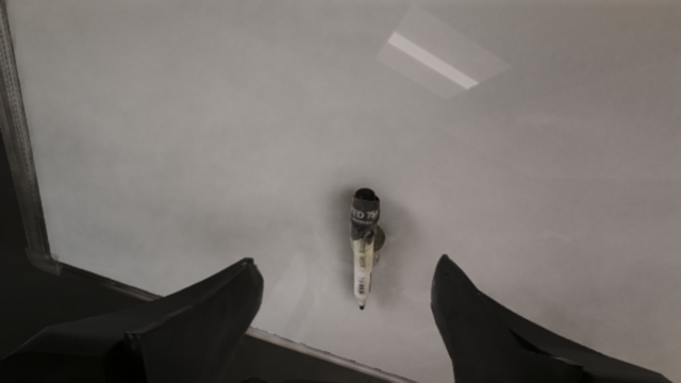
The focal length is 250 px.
The left-right offset of the whiteboard marker at pixel (361,222) with respect to the end effector is 1 cm to the right.
Viewed through the wrist-mounted camera, pixel (362,313) is displaced vertically from the gripper's boresight by 12 cm down.
The forward distance from the fingertips along the tool axis to pixel (358,54) is 6 cm.
To line the gripper up with pixel (358,54) in its own frame, it must move 11 cm up.
Pixel (595,226) lies roughly 21 cm from the fingertips.
From the hand's current position, pixel (362,313) is to the right.
For the fingertips to be even with pixel (362,313), the arm must advance 14 cm.
